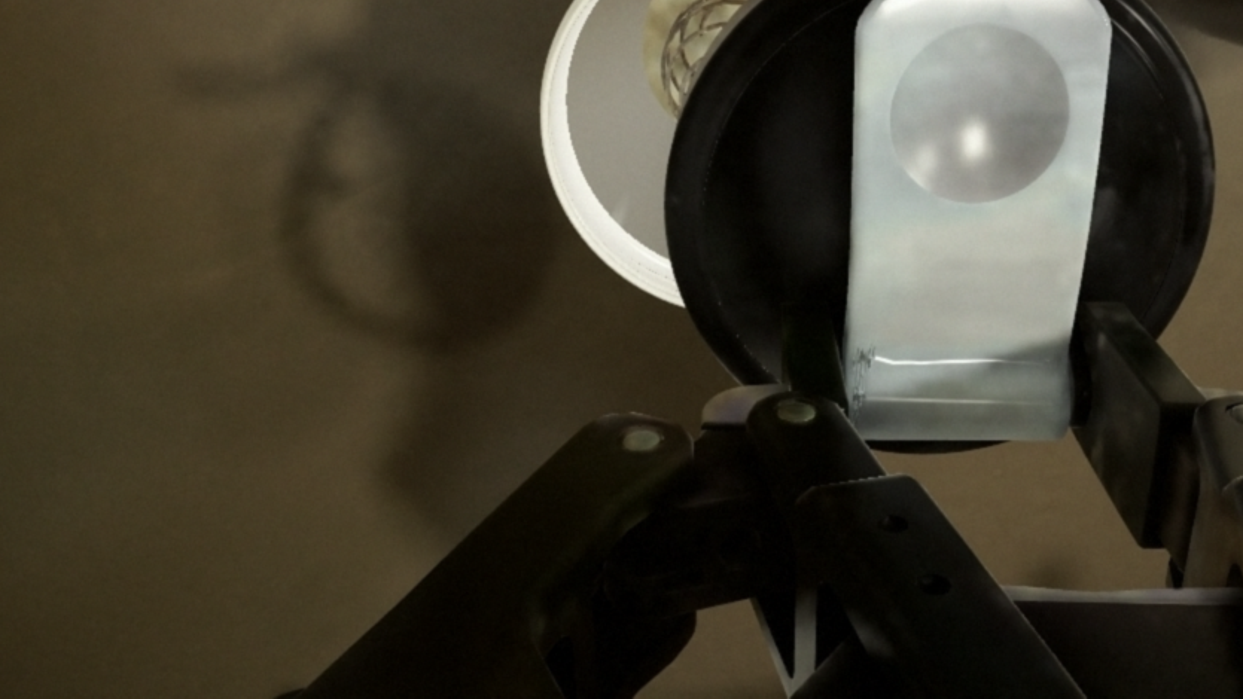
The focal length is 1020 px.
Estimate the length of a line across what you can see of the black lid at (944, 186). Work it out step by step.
True size ≈ 9.3 cm
Edges: (698, 65), (1180, 303)
Size in pixels = √((1180 - 698)² + (303 - 65)²) = 538 px
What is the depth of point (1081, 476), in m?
0.407
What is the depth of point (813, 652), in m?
0.101
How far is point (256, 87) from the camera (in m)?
0.362
